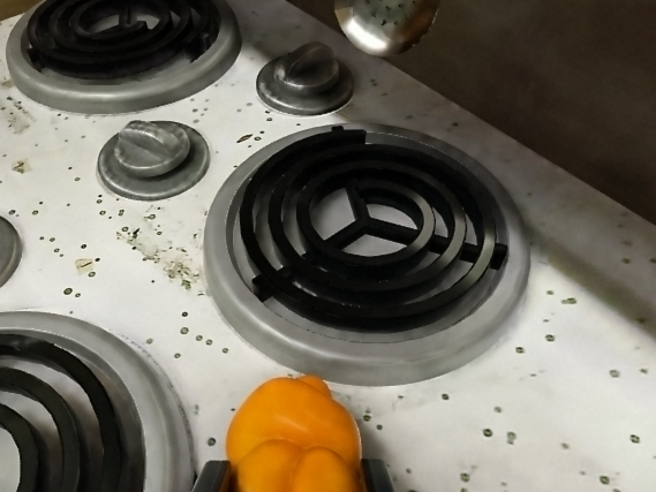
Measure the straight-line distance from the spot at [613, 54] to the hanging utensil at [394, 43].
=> 9 cm
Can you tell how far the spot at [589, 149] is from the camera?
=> 24 cm
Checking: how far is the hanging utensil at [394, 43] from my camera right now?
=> 21 cm
